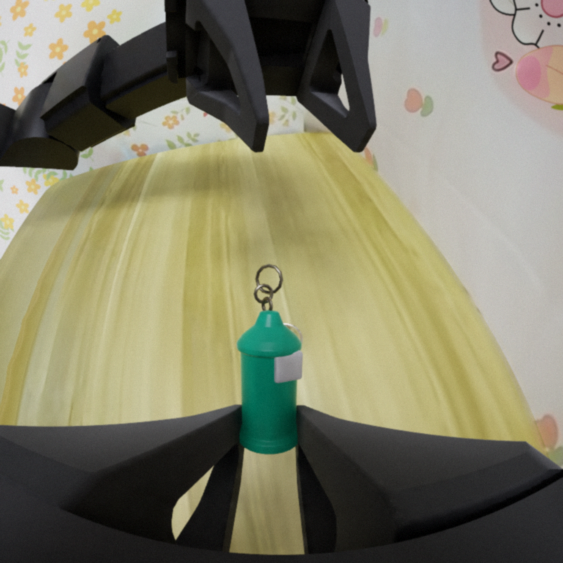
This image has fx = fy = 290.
Of point [481, 398] and the green charm seen at [262, 365], nearest the camera position is the green charm seen at [262, 365].
The z-distance from the camera to point [219, 34] is 7 cm.
The photo places point [150, 86] at a depth of 20 cm.
Point [219, 34] and the green charm seen at [262, 365] are 11 cm apart.
In this image, the depth of point [264, 396] is roughly 7 cm.
